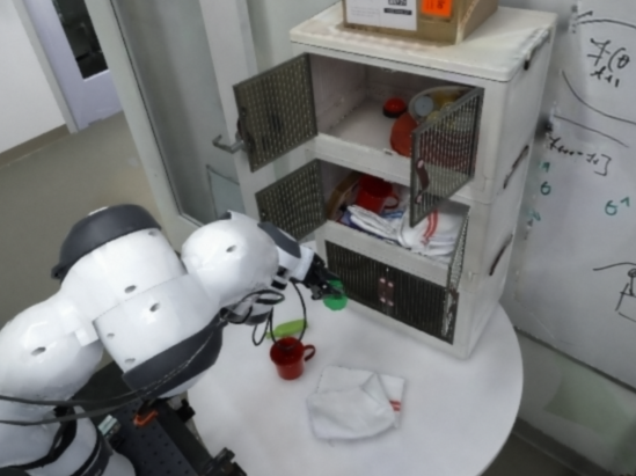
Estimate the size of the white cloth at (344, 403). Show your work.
True span ≈ 23.4 cm
Endpoints: (307, 399), (399, 411)
Span in the image = sqrt((399 - 307)^2 + (411 - 399)^2) = 93 px
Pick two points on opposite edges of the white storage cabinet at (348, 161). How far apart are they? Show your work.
True span ≈ 67.2 cm
Endpoints: (242, 140), (522, 196)
Span in the image = sqrt((522 - 242)^2 + (196 - 140)^2) = 286 px
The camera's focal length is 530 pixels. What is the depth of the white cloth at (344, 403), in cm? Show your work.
Depth = focal length * true span / span in the image = 530 * 23.4 / 93 = 133.4 cm
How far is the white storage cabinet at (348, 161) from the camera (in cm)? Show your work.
Depth = focal length * true span / span in the image = 530 * 67.2 / 286 = 124.5 cm
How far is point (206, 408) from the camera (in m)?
1.36
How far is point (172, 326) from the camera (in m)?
0.54
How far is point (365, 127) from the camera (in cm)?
132.4
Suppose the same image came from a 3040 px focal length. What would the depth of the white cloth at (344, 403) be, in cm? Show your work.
Depth = focal length * true span / span in the image = 3040 * 23.4 / 93 = 764.9 cm
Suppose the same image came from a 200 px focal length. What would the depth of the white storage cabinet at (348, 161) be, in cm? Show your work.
Depth = focal length * true span / span in the image = 200 * 67.2 / 286 = 47.0 cm
